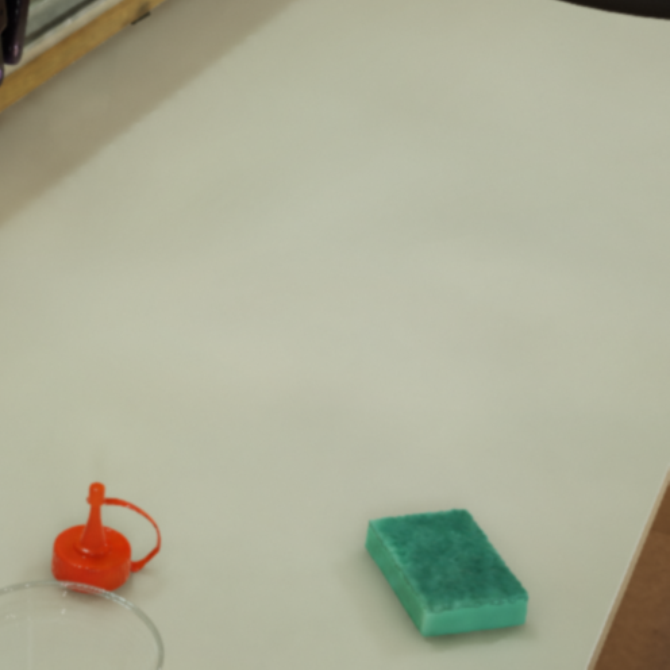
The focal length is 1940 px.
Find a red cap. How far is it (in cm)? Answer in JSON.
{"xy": [96, 562], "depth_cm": 102.0}
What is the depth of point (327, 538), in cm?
108.8
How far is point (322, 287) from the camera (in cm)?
135.4
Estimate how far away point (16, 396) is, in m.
1.189
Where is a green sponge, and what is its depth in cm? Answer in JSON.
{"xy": [447, 600], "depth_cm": 101.6}
